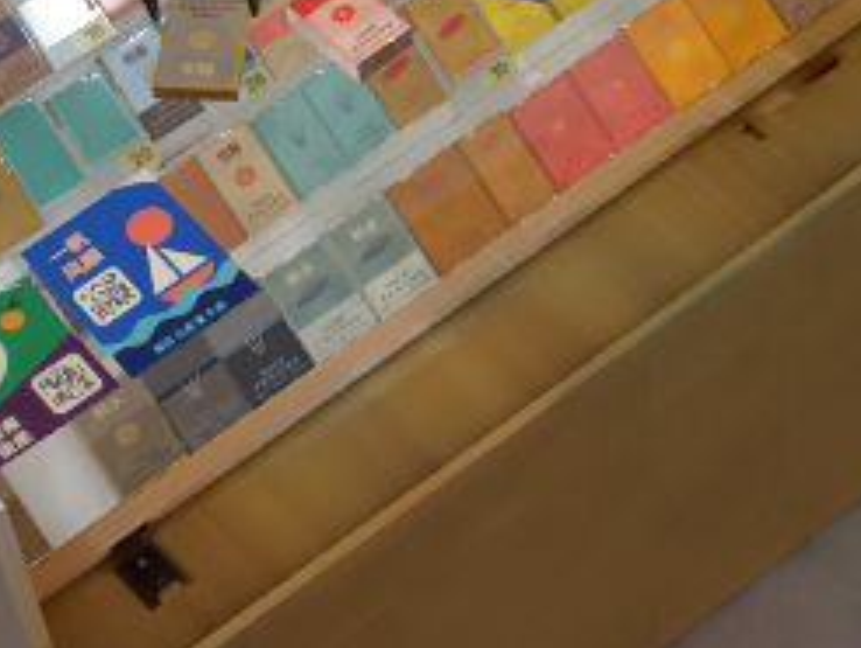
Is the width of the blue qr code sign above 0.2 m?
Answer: No
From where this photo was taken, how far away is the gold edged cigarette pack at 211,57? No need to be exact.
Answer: The depth is 2.4 m.
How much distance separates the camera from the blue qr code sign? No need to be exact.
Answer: 2.3 m from the camera.
